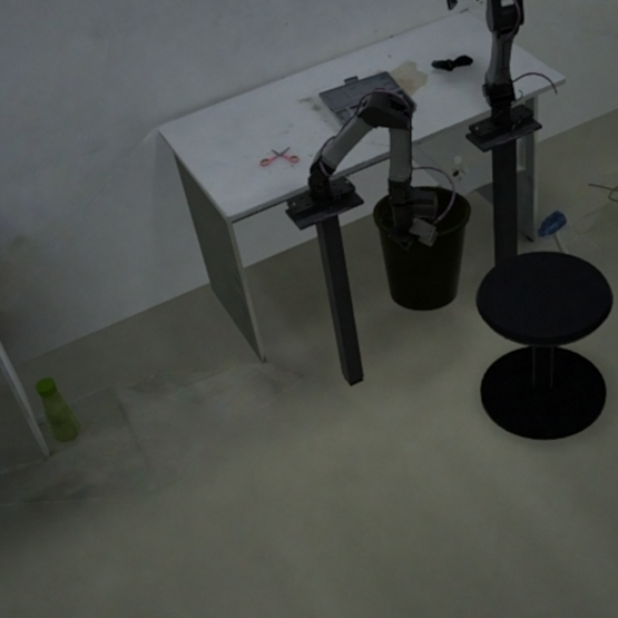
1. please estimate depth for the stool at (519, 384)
3.36 meters.
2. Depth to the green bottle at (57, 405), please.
3.43 meters.
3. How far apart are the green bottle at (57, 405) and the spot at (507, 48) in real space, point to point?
1.81 meters.
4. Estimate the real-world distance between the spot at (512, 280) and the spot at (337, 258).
0.53 meters.
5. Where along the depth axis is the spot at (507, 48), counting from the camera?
2.97 meters.
